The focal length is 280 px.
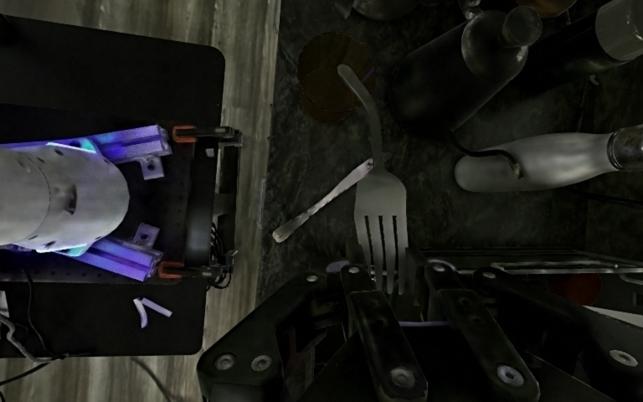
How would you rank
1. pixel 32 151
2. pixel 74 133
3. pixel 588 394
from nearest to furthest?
pixel 588 394 → pixel 32 151 → pixel 74 133

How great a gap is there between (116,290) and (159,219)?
0.506 feet

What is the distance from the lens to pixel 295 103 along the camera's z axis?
0.46 metres

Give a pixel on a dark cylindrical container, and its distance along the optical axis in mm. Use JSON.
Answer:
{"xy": [561, 48], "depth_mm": 429}

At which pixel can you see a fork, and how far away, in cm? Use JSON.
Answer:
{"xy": [374, 199], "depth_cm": 15.8}

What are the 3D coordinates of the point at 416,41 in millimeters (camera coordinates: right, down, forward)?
(163, -274, 489)

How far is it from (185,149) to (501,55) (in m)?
0.52

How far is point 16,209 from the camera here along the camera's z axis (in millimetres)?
287

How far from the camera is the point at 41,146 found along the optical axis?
0.37 m

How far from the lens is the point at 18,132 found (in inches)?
19.40

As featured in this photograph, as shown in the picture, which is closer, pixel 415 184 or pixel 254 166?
pixel 415 184

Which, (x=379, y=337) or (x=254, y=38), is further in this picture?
(x=254, y=38)

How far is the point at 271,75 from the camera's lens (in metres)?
1.26

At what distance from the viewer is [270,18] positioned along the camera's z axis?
49.65 inches

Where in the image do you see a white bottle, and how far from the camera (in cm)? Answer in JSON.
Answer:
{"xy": [545, 159], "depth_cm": 32.5}

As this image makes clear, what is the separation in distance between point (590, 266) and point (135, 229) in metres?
0.71

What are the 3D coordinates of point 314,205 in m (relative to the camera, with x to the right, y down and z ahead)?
(-0.012, 0.007, 0.461)

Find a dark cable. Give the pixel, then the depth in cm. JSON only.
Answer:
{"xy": [29, 320], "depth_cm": 47.0}

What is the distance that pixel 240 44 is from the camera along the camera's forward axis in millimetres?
1244

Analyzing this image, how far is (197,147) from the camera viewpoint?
21.80 inches

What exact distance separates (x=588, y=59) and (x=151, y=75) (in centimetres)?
71.6
